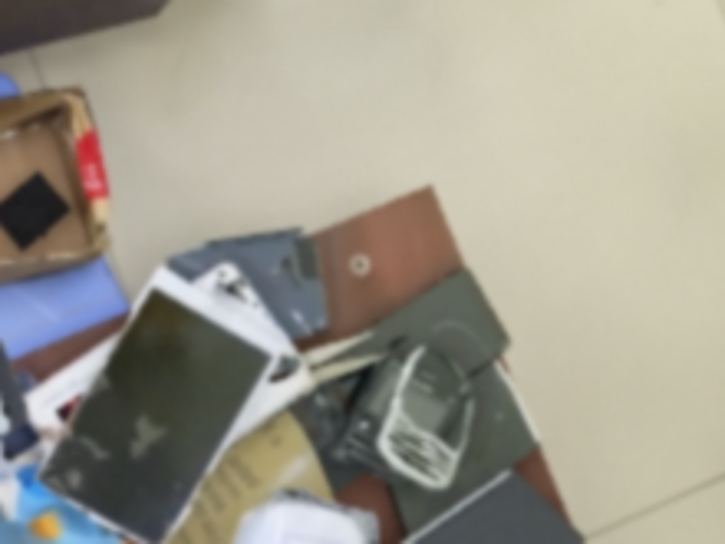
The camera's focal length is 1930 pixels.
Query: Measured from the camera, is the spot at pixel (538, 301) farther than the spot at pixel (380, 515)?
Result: Yes
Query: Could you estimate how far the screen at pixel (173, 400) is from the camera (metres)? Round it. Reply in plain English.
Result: Looks like 1.3 m.
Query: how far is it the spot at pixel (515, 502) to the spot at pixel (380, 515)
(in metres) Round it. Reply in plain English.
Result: Close to 0.1 m.
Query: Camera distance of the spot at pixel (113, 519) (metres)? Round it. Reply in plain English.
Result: The depth is 1.2 m.
